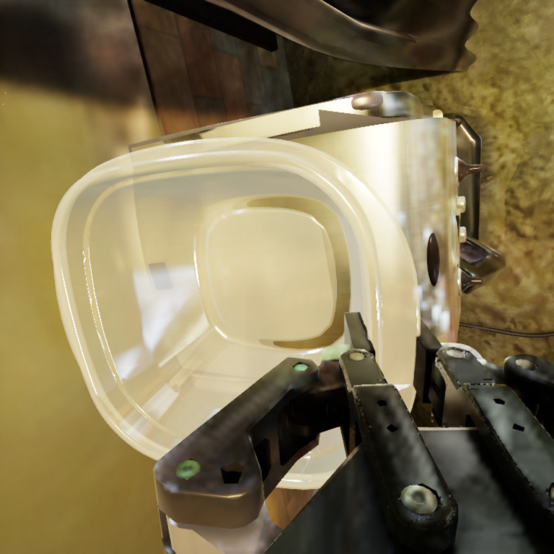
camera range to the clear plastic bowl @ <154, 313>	9 inches
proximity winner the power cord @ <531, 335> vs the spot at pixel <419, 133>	the spot at pixel <419, 133>
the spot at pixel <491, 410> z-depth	3 inches
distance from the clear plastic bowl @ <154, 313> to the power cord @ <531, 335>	20 inches
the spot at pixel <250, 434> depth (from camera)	4 inches
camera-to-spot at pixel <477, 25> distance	17 inches
